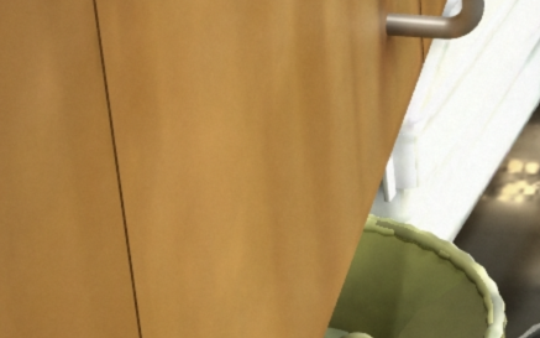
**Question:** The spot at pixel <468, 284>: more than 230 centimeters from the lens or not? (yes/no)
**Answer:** No

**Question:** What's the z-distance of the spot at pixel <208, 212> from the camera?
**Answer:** ~74.8 centimeters

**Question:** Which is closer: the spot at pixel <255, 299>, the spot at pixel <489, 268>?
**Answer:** The spot at pixel <255, 299>

